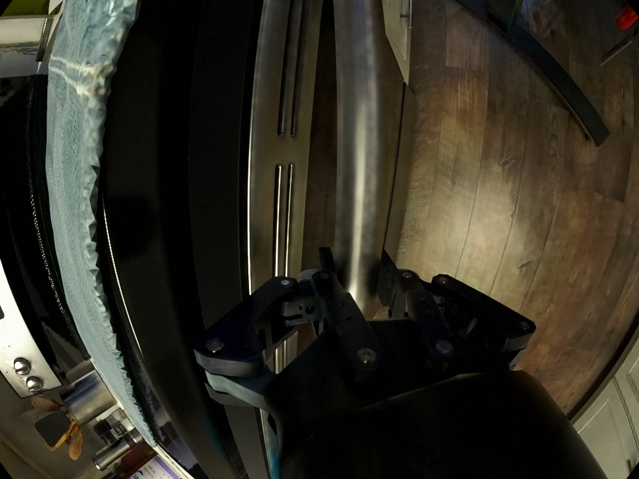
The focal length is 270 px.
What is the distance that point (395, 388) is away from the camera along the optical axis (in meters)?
0.066

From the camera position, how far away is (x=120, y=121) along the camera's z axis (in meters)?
0.092

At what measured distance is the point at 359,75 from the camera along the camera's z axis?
0.103 meters

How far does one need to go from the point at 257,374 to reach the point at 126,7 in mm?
142

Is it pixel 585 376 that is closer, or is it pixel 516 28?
pixel 516 28

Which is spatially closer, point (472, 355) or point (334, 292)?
point (472, 355)

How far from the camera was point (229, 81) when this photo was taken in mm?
109

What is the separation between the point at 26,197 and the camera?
32.6 cm

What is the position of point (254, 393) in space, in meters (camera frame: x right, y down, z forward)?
(-0.020, 0.047, 0.071)

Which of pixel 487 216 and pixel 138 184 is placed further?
pixel 487 216

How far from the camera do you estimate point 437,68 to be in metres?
0.719

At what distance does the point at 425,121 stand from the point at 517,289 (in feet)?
2.267

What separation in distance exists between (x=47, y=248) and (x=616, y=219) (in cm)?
169.4

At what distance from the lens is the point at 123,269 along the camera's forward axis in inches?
4.43

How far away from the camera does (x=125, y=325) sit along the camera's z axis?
0.134 m

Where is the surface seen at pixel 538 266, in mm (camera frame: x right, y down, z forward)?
(783, 97, 731)

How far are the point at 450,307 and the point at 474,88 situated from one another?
2.918 feet
